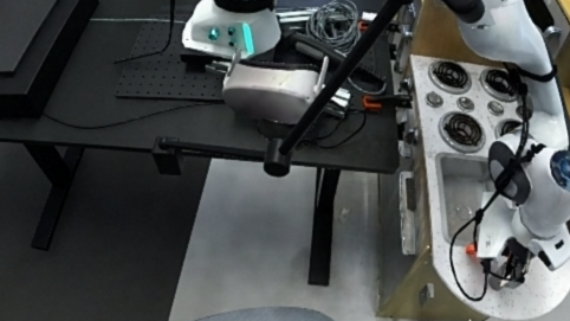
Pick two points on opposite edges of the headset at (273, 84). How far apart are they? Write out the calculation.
Actual size: about 10.9 cm
Edges: (271, 119), (276, 62)
Size in the image = sqrt((276 - 271)^2 + (119 - 62)^2) = 57 px
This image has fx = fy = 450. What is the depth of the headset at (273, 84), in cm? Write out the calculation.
Depth = focal length * actual size / size in the image = 450 * 10.9 / 57 = 86.1 cm
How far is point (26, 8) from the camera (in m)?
1.086
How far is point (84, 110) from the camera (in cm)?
100.0
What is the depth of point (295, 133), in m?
0.579
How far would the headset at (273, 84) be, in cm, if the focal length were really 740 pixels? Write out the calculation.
Depth = focal length * actual size / size in the image = 740 * 10.9 / 57 = 141.5 cm
